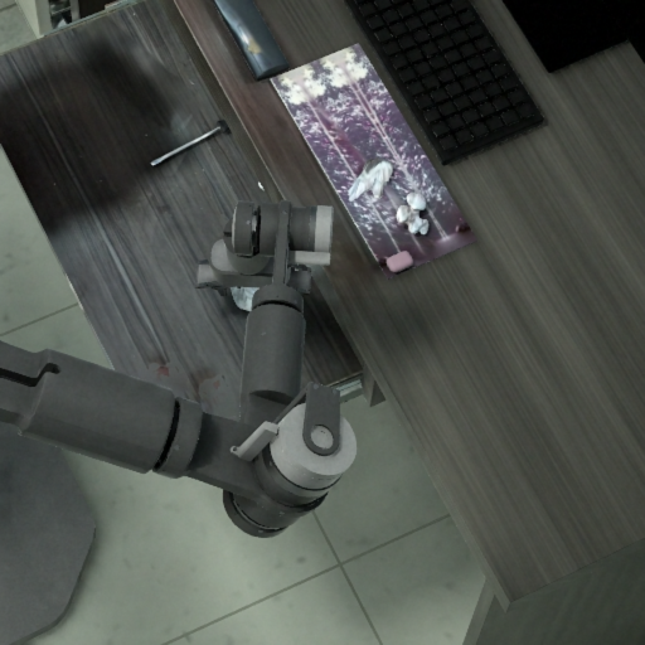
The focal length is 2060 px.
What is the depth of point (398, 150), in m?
2.471
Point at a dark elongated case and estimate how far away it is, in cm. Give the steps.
Pixel: (250, 19)
Opposite edges: (235, 43), (266, 25)
Size in the image = √((266 − 235)² + (43 − 25)²) = 36 px
Physical size ≈ 4.4 cm
Distance = focal length × physical size ÷ size in the image = 2060 × 4.4 ÷ 36 = 251.8 cm
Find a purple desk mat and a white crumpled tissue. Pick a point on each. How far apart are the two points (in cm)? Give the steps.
Purple desk mat: at (363, 116), depth ≈ 249.0 cm
White crumpled tissue: at (378, 168), depth ≈ 244.4 cm
Gap in the image plane ≈ 6.8 cm
Depth gap = 249.0 − 244.4 = 4.6 cm
Total distance = √(gap in the image plane² + depth gap²) = √(6.8² + 4.6²) = 8.2 cm
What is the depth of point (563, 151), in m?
2.484
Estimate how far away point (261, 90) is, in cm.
250.3
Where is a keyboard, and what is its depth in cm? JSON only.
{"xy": [437, 85], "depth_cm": 249.2}
